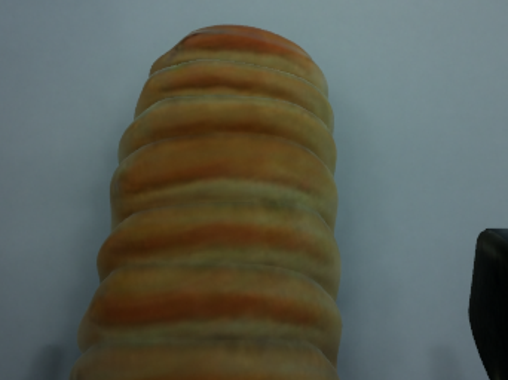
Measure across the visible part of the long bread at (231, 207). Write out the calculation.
True span: about 6.2 cm
Edge pixels: (109, 207), (338, 207)
Span in pixels = 338 - 109 = 229 px
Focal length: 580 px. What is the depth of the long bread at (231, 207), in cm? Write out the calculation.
Depth = focal length * true span / span in pixels = 580 * 6.2 / 229 = 15.7 cm
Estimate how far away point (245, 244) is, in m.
0.14
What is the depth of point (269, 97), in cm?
17.0
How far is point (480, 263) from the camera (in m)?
0.11
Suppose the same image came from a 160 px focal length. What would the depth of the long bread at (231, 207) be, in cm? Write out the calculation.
Depth = focal length * true span / span in pixels = 160 * 6.2 / 229 = 4.3 cm
